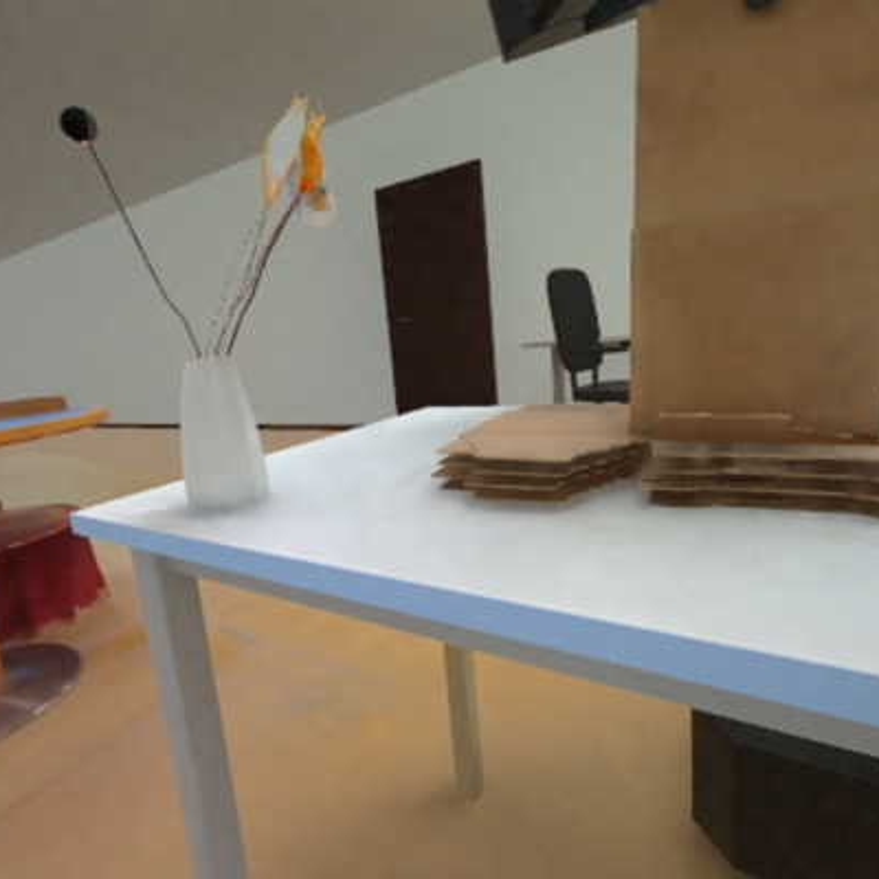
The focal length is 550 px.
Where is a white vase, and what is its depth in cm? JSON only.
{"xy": [240, 475], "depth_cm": 43.9}
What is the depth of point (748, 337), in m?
0.390
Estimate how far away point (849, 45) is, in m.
0.343
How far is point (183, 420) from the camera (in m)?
0.439
